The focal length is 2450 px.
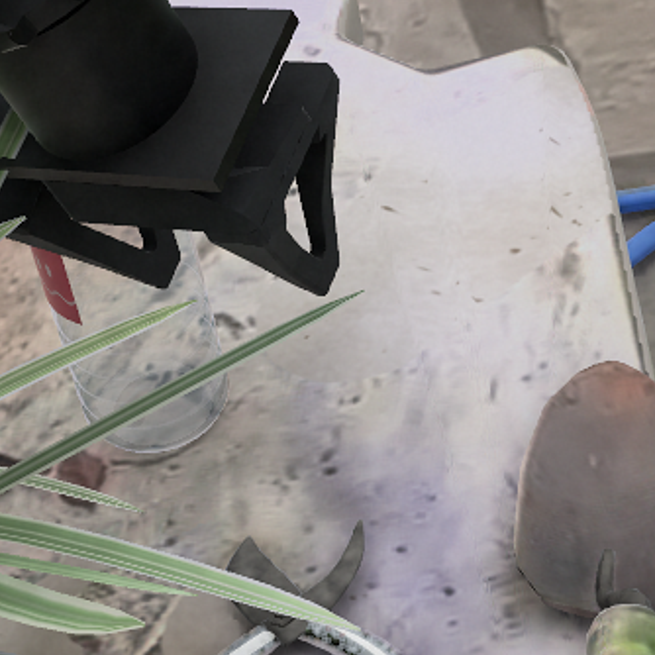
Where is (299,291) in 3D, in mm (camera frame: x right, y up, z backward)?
(-13, 16, -1078)

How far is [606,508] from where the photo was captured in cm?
96.1

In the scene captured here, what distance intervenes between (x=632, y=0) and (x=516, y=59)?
3.769ft

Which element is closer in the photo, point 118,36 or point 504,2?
point 118,36

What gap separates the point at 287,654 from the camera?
0.936m

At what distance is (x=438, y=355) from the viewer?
1037 mm

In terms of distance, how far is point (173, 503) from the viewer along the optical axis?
3.281ft

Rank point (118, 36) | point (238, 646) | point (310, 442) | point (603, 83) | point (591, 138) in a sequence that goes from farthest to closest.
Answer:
point (603, 83) → point (591, 138) → point (310, 442) → point (238, 646) → point (118, 36)

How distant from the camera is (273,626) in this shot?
0.932 m

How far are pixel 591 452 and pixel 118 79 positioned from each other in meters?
0.338

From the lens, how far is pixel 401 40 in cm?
229.7

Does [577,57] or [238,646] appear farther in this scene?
[577,57]

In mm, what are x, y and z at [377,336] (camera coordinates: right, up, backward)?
(22, -4, -1051)

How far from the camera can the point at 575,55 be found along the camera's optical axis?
7.358ft

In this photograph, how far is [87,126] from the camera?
0.723 metres

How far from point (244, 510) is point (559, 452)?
130mm

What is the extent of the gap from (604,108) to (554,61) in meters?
1.031
